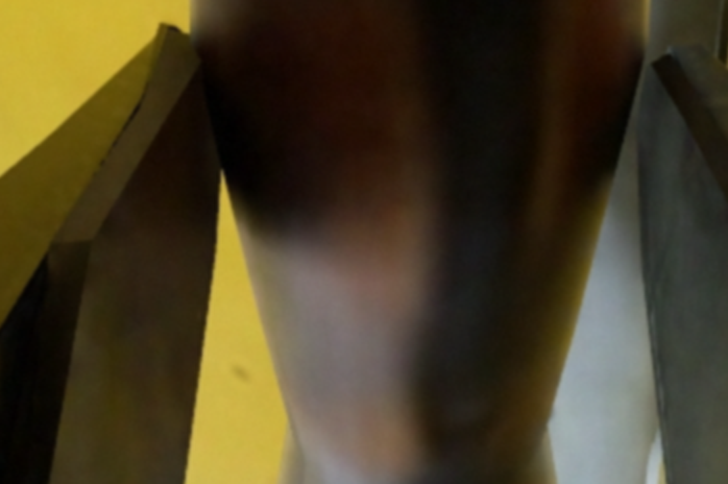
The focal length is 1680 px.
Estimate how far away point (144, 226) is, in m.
0.11
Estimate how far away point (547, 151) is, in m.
0.13
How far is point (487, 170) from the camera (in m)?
0.13
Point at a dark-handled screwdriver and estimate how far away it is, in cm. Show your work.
Position in the image: (459, 117)
Edge pixels: (190, 12), (648, 12)
Apparent span = 648 - 190 = 458 px
Real span ≈ 3.5 cm
Distance from the camera = focal length * real span / apparent span = 1680 * 3.5 / 458 = 12.8 cm
